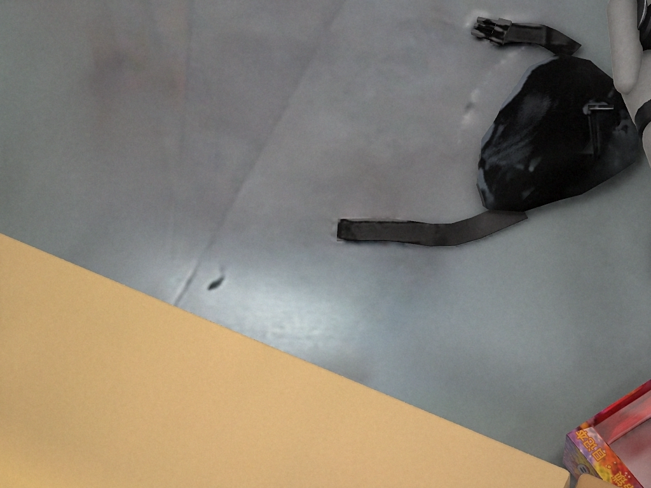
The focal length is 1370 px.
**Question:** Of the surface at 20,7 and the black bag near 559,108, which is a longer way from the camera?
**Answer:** surface at 20,7

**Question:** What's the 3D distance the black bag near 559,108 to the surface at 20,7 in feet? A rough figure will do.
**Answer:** 3

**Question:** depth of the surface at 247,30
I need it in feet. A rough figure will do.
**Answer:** 7

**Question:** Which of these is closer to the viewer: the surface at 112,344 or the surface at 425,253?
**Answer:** surface at 112,344

